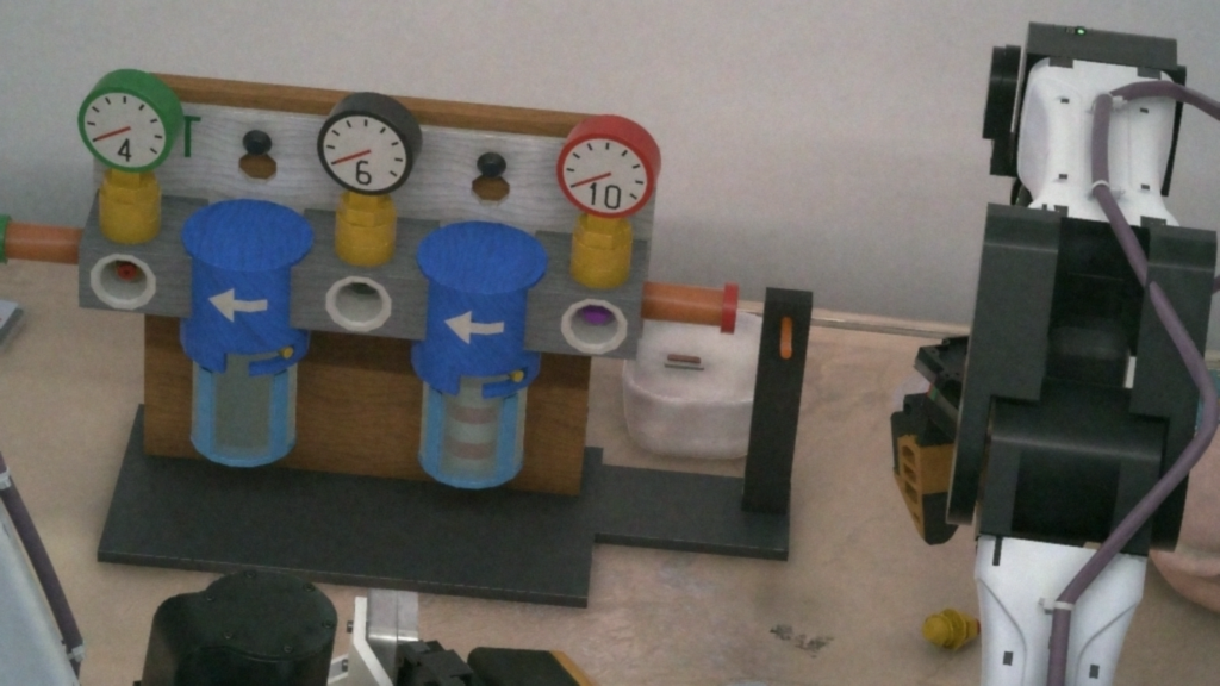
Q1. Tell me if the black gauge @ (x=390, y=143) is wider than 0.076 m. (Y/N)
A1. N.

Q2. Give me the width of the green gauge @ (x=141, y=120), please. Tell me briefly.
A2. 0.05 m, roughly.

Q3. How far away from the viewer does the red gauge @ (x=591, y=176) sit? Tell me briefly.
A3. Approximately 1.81 m.

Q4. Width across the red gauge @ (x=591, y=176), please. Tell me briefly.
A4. About 0.05 m, judging by the image.

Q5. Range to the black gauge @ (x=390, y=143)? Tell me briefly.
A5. 1.80 m from the camera.

